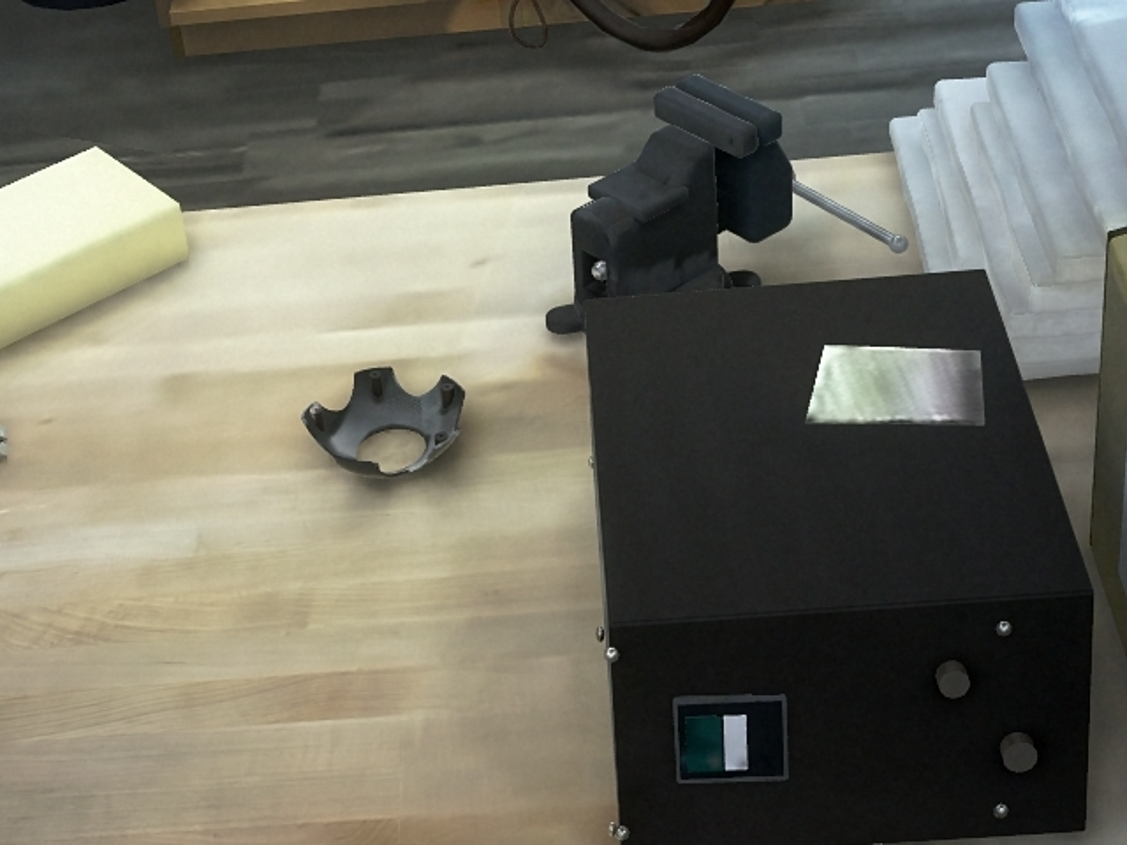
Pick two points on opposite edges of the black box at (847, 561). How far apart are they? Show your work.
Actual span ≈ 25.9 cm
Edges: (600, 577), (1079, 547)
Span in the image = sqrt((1079 - 600)^2 + (577 - 547)^2) = 480 px
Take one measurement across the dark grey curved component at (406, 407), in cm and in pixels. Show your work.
Actual span ≈ 10.0 cm
Edges: (334, 457), (449, 378)
Span in the image = sqrt((449 - 334)^2 + (457 - 378)^2) = 140 px
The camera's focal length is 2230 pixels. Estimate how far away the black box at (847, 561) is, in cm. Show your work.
Distance = focal length * actual span / span in the image = 2230 * 25.9 / 480 = 120.3 cm
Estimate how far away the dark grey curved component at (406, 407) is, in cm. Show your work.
Distance = focal length * actual span / span in the image = 2230 * 10.0 / 140 = 159.3 cm
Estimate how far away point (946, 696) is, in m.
1.186
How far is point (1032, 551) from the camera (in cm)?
120.2
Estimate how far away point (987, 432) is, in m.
1.288
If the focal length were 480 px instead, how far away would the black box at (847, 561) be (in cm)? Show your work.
Distance = focal length * actual span / span in the image = 480 * 25.9 / 480 = 25.9 cm
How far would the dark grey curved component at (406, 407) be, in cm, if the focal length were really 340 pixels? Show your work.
Distance = focal length * actual span / span in the image = 340 * 10.0 / 140 = 24.3 cm
